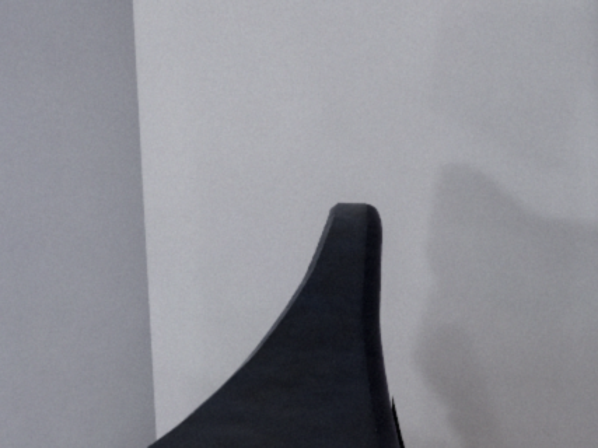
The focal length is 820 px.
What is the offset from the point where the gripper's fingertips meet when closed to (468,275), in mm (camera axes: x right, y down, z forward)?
(-8, 7, 43)

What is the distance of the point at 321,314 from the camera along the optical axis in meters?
0.090

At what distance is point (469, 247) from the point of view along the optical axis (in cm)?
16.8

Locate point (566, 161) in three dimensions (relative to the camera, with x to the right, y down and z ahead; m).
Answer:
(0.050, -0.012, 0.153)

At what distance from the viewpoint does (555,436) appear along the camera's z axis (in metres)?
0.167

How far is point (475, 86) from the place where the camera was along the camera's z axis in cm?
16.0

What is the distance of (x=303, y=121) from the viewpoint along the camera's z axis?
18.4cm

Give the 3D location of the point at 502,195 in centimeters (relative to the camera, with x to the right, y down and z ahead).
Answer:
(4.0, -0.6, 16.2)

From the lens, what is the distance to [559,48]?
5.89 inches

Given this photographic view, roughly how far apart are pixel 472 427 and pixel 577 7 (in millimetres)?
90

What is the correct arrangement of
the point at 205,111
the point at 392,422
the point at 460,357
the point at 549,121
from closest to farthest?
the point at 392,422
the point at 549,121
the point at 460,357
the point at 205,111

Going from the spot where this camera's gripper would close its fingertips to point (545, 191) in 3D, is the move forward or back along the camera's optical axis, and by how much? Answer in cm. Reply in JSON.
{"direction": "forward", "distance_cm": 3.0}

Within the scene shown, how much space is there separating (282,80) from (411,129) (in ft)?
0.110

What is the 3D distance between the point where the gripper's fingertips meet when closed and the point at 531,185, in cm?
3.3

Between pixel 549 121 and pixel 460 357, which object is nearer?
pixel 549 121

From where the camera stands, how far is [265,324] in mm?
204

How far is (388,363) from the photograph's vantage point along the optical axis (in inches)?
7.32

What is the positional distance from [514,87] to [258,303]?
3.30 inches

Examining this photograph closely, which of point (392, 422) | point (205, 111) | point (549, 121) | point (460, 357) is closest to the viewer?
point (392, 422)

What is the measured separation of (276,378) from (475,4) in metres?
0.104

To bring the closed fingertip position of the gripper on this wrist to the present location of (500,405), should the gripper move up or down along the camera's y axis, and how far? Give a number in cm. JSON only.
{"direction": "down", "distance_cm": 3.5}

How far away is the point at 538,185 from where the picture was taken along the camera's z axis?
0.157 metres

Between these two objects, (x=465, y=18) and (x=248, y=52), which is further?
(x=248, y=52)

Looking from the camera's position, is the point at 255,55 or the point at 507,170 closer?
the point at 507,170

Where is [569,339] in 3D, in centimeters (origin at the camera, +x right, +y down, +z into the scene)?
(5.3, 2.3, 16.1)

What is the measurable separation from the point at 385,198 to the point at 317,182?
18mm
